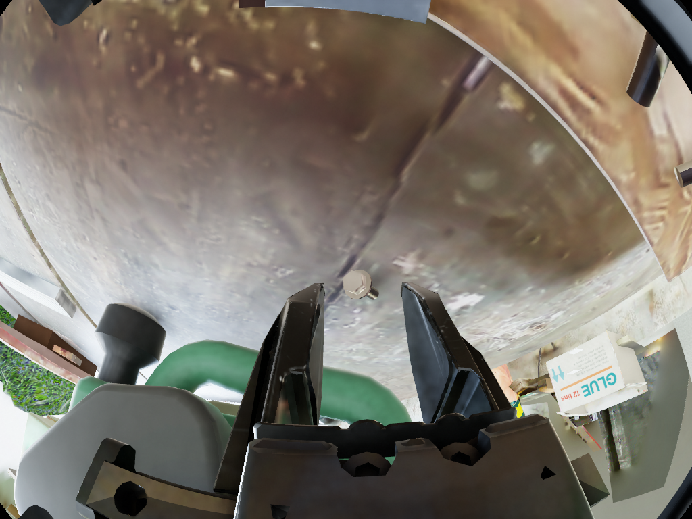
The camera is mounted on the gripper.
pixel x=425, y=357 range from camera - 7.3 centimetres
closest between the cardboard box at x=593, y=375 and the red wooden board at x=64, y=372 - The red wooden board
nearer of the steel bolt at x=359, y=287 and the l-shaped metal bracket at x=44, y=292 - The steel bolt
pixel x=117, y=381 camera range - 13.1 centimetres
